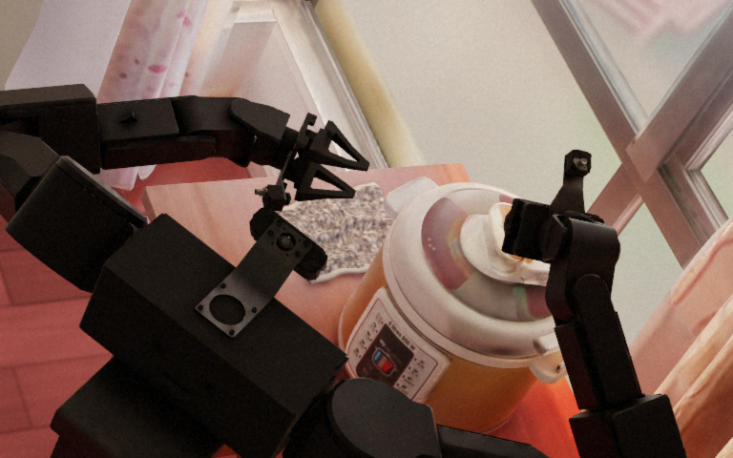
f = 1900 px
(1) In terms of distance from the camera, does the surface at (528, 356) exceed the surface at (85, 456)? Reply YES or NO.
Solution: YES
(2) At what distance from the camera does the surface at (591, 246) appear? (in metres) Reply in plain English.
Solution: I'd estimate 2.16 metres.
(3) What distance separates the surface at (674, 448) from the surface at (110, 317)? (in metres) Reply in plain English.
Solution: I get 0.64 metres.
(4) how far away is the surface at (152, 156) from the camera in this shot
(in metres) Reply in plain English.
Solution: It's 2.45 metres away.
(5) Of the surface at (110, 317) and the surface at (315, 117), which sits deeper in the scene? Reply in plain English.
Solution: The surface at (315, 117), by depth.
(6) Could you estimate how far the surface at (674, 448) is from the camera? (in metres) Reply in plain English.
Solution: The camera is 2.13 metres from the surface at (674, 448).
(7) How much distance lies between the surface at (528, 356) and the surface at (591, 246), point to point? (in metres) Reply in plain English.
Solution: My estimate is 0.31 metres.
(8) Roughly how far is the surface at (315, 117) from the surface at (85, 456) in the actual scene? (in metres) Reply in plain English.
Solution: I get 0.65 metres.
